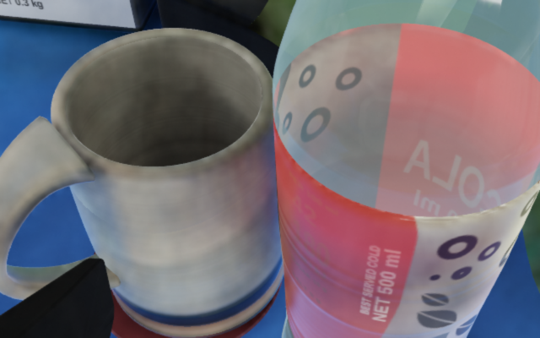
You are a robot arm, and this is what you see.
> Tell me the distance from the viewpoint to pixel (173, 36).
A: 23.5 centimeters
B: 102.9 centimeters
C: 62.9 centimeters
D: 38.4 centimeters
A
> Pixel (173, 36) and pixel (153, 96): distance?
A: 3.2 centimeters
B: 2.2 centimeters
A
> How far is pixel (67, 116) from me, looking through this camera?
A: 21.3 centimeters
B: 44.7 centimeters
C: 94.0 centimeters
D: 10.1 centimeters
A
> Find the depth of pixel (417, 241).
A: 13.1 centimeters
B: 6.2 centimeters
A
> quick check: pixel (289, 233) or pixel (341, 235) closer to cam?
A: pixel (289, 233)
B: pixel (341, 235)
B
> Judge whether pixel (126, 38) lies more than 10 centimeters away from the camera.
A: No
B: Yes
B
